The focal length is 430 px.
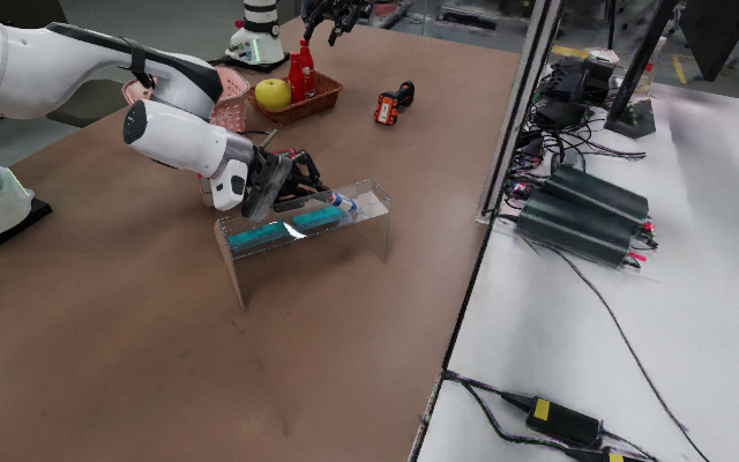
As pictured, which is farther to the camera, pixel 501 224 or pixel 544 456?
pixel 501 224

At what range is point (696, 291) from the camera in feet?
3.004

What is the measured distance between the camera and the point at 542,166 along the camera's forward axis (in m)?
1.245

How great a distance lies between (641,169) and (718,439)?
80.9 cm

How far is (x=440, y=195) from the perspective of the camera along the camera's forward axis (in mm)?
1113

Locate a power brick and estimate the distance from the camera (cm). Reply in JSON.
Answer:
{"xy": [573, 422], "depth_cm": 66.3}

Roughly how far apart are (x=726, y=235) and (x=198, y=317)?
1.237 m

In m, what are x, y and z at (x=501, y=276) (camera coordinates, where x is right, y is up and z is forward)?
(0.283, -0.098, 0.920)

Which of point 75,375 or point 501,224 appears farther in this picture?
point 501,224

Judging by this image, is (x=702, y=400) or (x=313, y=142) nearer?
(x=702, y=400)

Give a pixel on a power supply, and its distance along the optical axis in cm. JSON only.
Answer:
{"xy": [546, 218], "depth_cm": 98.7}

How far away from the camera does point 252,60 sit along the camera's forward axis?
1.600 meters

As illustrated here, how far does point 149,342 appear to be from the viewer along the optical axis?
2.488 feet

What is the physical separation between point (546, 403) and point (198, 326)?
0.613 m

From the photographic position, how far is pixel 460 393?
72.1 cm

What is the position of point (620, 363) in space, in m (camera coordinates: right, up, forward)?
(0.455, -0.239, 0.778)

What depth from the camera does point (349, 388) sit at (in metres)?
0.713

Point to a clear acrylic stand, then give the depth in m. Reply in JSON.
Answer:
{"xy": [366, 213], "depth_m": 0.798}

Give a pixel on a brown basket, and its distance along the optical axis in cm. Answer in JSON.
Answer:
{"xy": [277, 117], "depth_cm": 129.8}

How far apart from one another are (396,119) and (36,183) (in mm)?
988

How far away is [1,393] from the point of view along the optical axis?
679 millimetres
